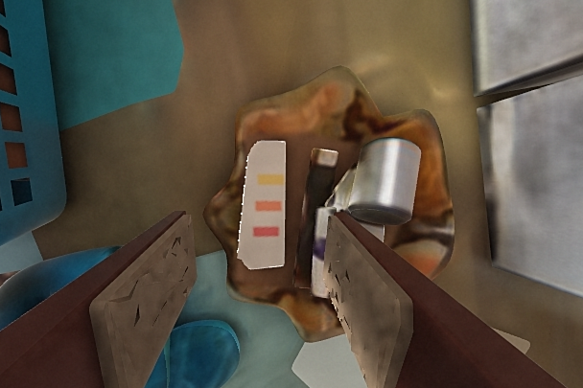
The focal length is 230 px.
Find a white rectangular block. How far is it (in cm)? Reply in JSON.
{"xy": [269, 210], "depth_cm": 13.5}
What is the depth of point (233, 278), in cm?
13.8
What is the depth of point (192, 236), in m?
0.067
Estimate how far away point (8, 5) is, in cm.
10.3
